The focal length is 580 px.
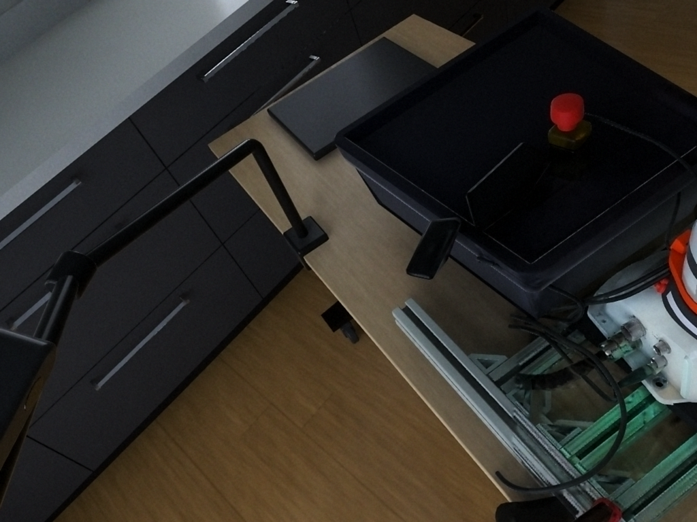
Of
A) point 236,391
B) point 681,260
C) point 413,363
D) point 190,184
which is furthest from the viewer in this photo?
point 236,391

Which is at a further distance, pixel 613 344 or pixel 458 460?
pixel 458 460

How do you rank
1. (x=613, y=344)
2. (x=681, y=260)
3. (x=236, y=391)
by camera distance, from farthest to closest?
(x=236, y=391) > (x=613, y=344) > (x=681, y=260)

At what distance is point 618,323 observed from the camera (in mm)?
743

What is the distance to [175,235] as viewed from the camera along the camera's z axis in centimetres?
155.1

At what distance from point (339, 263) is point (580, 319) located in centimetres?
41.7

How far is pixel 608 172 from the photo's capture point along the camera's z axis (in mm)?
746

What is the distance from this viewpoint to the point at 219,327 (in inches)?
70.86

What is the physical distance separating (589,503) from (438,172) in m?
0.462

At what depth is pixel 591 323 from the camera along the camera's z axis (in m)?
0.763

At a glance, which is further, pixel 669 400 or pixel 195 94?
pixel 195 94

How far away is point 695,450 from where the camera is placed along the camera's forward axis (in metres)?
0.653

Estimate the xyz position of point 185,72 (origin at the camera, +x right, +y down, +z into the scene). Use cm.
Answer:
(-38.8, -44.9, 138.4)

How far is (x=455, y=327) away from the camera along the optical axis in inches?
34.63

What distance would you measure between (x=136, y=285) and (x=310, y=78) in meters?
0.748

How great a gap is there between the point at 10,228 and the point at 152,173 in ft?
1.108

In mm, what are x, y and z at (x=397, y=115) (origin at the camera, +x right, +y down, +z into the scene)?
(80, -234, 938)

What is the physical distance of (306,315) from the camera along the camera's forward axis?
1.931 meters

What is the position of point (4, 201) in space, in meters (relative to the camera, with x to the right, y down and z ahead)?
(-0.707, -0.122, 1.196)

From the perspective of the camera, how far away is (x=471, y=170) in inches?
32.18

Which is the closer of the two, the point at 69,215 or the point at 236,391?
the point at 69,215

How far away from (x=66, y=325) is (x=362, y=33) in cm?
115.2

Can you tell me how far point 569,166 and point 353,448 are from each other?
1101mm
